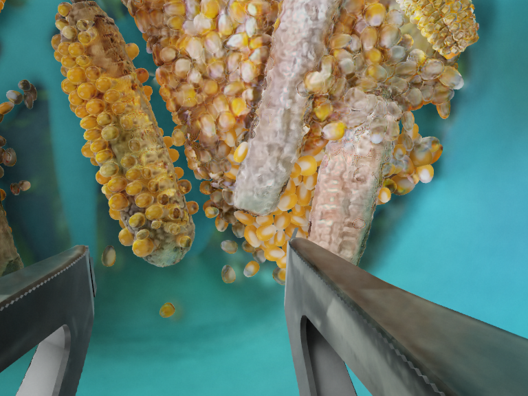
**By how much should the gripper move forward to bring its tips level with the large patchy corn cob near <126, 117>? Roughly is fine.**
12cm

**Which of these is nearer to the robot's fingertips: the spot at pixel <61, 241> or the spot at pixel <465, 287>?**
the spot at pixel <465, 287>

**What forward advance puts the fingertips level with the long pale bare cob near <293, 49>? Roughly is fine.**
13cm

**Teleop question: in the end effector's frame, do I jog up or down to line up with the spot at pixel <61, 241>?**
down

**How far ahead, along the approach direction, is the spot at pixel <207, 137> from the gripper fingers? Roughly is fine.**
13cm

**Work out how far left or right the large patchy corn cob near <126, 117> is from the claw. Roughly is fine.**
left by 4cm

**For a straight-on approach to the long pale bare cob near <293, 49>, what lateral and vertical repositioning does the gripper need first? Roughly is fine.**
right by 4cm, then up by 3cm

